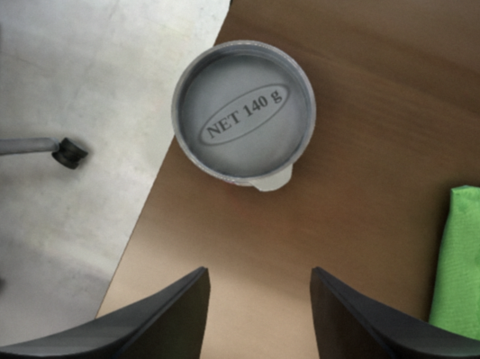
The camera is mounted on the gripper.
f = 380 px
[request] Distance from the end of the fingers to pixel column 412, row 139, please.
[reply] I'd put it at 14.7 centimeters.
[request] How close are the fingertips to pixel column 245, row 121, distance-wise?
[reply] The fingertips are 7.9 centimeters from pixel column 245, row 121.
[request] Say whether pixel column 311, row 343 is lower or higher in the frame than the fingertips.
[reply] Pixel column 311, row 343 is lower in the frame.
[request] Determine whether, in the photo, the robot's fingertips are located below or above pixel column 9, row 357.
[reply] In the photo, the robot's fingertips are above pixel column 9, row 357.
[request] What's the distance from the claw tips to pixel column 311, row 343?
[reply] 11.4 centimeters, roughly.
